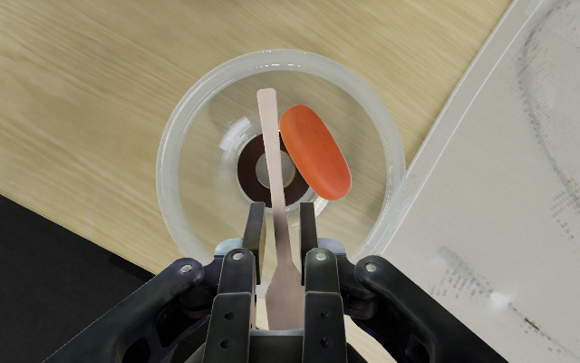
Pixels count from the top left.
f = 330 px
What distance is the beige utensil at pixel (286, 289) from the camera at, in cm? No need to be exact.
The depth of the beige utensil at pixel (286, 289) is 16 centimetres.
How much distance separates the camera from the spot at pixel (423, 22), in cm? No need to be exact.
The spot at pixel (423, 22) sits 31 centimetres from the camera.
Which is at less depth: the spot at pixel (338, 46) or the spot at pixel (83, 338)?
When the spot at pixel (338, 46) and the spot at pixel (83, 338) are compared by distance to the camera, the closer is the spot at pixel (83, 338).
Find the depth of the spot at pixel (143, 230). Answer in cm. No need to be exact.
Along the camera's viewing axis, the spot at pixel (143, 230) is 30 centimetres out.
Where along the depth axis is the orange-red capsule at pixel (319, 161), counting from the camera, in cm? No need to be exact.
The distance from the camera to the orange-red capsule at pixel (319, 161) is 26 centimetres.
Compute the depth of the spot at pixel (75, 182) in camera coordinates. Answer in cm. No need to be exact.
The camera sees the spot at pixel (75, 182) at a depth of 29 centimetres.
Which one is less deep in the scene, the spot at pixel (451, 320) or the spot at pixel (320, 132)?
Of the spot at pixel (320, 132) and the spot at pixel (451, 320), the one nearer the lens is the spot at pixel (451, 320).
